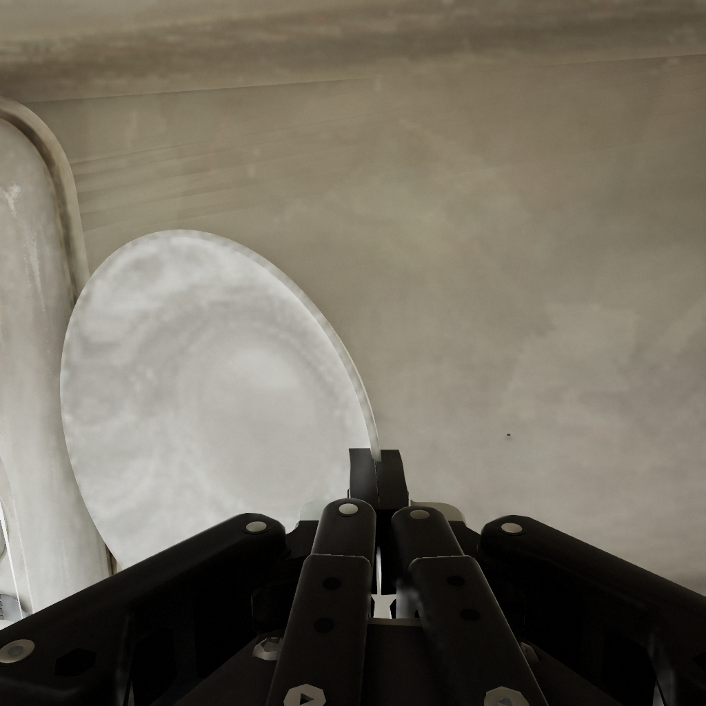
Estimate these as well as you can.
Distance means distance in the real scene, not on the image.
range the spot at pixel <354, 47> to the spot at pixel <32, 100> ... 13.8 cm
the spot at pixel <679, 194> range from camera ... 21.8 cm
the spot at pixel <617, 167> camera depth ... 22.1 cm
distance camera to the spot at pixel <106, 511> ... 24.8 cm
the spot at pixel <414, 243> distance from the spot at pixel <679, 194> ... 9.0 cm
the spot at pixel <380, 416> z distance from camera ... 26.6 cm
